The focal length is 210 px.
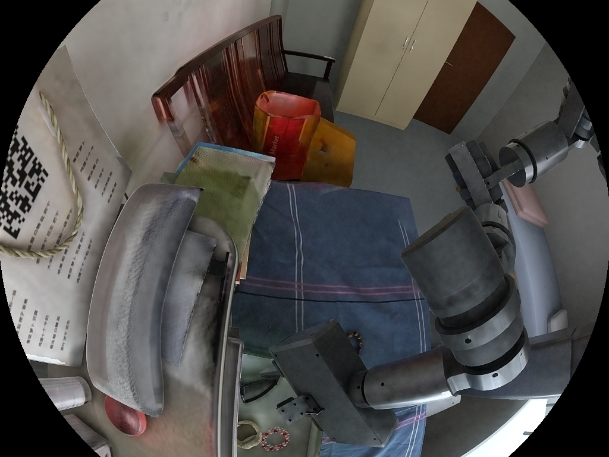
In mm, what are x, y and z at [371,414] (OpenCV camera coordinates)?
(69, 190, 149)

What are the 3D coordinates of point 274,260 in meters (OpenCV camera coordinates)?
(-0.065, 0.069, 0.449)

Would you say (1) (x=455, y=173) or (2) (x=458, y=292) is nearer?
(2) (x=458, y=292)

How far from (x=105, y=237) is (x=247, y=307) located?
29.5 cm

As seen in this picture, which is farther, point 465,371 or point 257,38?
point 257,38

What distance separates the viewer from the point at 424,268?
0.331 feet

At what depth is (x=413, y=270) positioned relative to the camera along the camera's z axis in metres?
0.11

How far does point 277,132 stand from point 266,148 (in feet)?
0.30

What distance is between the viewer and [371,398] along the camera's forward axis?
13.4 cm

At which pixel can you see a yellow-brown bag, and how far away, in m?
[336,142], 0.697 m

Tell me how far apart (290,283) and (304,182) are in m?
0.28

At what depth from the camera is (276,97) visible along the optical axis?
30.50 inches

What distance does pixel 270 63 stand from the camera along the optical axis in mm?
1144

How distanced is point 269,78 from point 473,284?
1501mm

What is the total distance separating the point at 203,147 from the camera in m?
0.42

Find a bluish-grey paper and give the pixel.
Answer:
[173, 308]

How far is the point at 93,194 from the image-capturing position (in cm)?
13.8

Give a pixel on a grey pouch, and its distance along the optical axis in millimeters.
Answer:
[156, 248], 161 millimeters

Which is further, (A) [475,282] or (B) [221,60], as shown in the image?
(B) [221,60]

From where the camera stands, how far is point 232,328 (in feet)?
0.69
